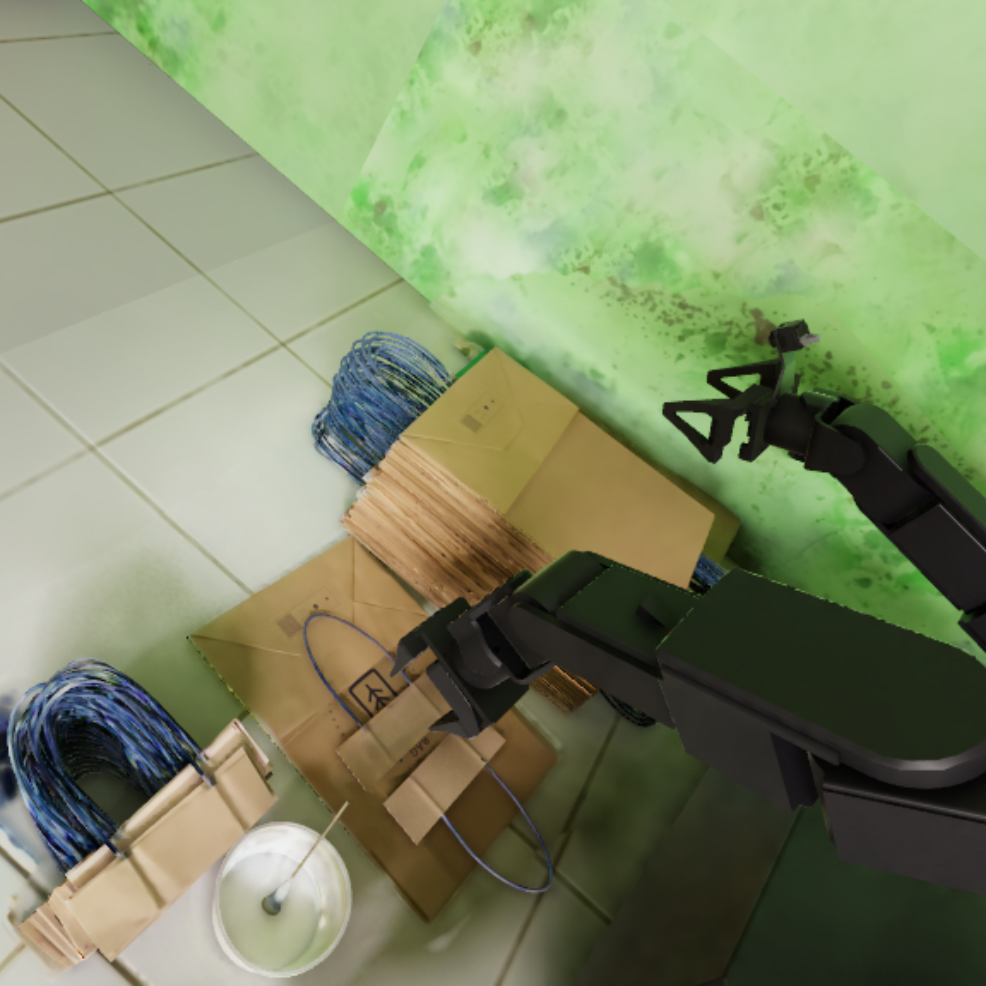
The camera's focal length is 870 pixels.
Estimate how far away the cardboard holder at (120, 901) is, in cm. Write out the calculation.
True span ≈ 15.8 cm
Opposite edges: (86, 932), (265, 777)
Span in the image = √((265 - 86)² + (932 - 777)²) = 237 px
Distance from the camera = focal length · true span / span in the image = 870 · 15.8 / 237 = 58.0 cm
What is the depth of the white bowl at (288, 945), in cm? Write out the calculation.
True span ≈ 10.6 cm
Opposite edges: (214, 899), (350, 899)
Span in the image = 350 - 214 = 136 px
Distance from the camera = focal length · true span / span in the image = 870 · 10.6 / 136 = 67.8 cm
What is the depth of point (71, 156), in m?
1.132
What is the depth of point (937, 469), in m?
0.814
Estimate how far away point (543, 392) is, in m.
1.002
